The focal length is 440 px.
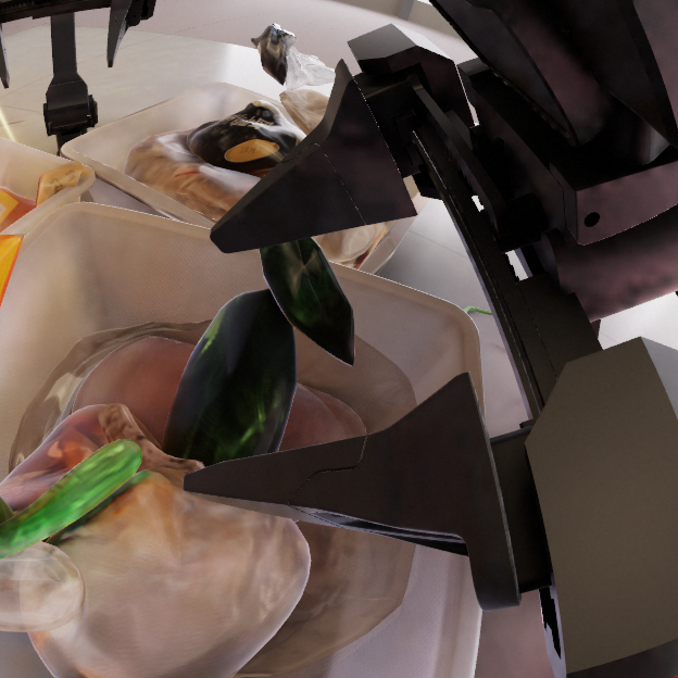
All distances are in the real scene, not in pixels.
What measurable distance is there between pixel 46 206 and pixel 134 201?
0.364ft

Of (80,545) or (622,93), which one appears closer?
(622,93)

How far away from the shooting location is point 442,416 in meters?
0.06

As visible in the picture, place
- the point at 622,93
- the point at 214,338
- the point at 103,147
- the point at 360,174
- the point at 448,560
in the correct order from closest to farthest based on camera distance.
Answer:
the point at 622,93 < the point at 360,174 < the point at 448,560 < the point at 214,338 < the point at 103,147

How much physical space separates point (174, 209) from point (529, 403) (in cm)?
40.0

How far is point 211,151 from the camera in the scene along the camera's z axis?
18.62 inches

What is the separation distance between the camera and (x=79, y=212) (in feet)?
1.05

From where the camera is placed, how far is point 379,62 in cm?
11.5

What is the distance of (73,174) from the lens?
382 mm

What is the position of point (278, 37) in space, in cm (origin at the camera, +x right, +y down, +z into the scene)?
(-6.1, -36.1, 43.0)

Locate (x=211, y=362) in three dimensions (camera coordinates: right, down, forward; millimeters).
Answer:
(-82, 15, 272)

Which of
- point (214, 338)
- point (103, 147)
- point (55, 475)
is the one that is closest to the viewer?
point (55, 475)

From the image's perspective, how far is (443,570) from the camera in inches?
9.25

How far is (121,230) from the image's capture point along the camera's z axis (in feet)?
1.09

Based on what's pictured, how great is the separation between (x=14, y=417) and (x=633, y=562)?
0.39 m

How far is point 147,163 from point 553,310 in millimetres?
512

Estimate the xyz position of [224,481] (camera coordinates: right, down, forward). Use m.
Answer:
(-0.024, 0.030, 0.085)

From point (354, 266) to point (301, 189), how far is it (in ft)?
1.29

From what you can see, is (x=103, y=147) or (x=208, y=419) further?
(x=103, y=147)

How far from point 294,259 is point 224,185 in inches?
10.18

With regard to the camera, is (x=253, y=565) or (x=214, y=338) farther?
(x=214, y=338)

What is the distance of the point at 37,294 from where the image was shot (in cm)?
30.0

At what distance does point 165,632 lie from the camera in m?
0.17
